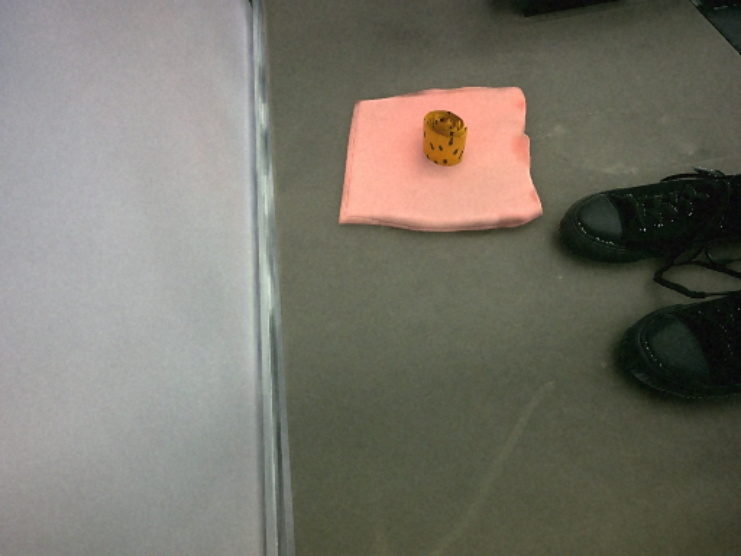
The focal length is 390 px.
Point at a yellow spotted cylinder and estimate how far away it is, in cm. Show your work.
Position in the image: (442, 151)
Edge pixels: (445, 110), (445, 166)
Span in pixels = 166 − 110 = 56 px
Actual span ≈ 6.9 cm
Distance from the camera = focal length × actual span ÷ span in pixels = 390 × 6.9 ÷ 56 = 48.1 cm
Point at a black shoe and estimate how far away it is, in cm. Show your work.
Position in the image: (682, 343)
Edge pixels: (680, 304), (680, 396)
Span in pixels = 396 − 304 = 92 px
Actual span ≈ 9.1 cm
Distance from the camera = focal length × actual span ÷ span in pixels = 390 × 9.1 ÷ 92 = 38.6 cm
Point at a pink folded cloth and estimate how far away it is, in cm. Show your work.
Position in the image: (447, 197)
Edge pixels: (346, 164), (529, 155)
Span in pixels = √((529 − 346)² + (164 − 155)²) = 183 px
Actual span ≈ 24.7 cm
Distance from the camera = focal length × actual span ÷ span in pixels = 390 × 24.7 ÷ 183 = 52.6 cm
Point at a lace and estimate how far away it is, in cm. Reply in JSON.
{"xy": [682, 288], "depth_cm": 39.9}
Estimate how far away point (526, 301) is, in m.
0.441
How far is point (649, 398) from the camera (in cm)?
38.4
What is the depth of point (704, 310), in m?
0.374
